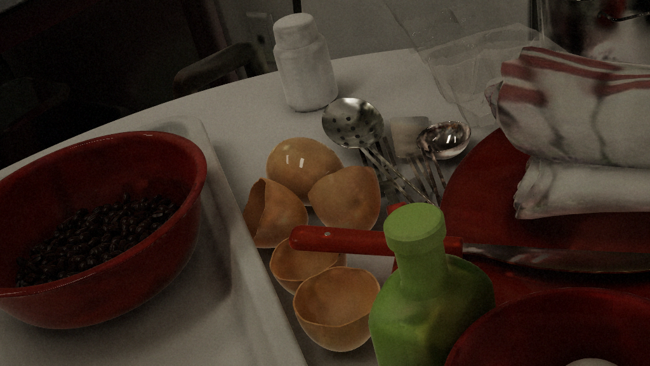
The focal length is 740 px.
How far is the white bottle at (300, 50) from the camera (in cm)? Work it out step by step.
Real span ≈ 7.9 cm
Opposite edges: (291, 14), (315, 109)
Apparent span = √((315 - 291)² + (109 - 14)²) = 98 px
Depth = focal length · real span / apparent span = 740 · 7.9 / 98 = 59.7 cm
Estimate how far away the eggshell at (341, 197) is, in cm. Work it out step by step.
Real span ≈ 4.4 cm
Opposite edges: (308, 197), (380, 197)
Apparent span = 380 - 308 = 72 px
Depth = focal length · real span / apparent span = 740 · 4.4 / 72 = 45.2 cm
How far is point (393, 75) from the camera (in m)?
0.636
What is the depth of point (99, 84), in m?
2.088
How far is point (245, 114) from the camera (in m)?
0.637
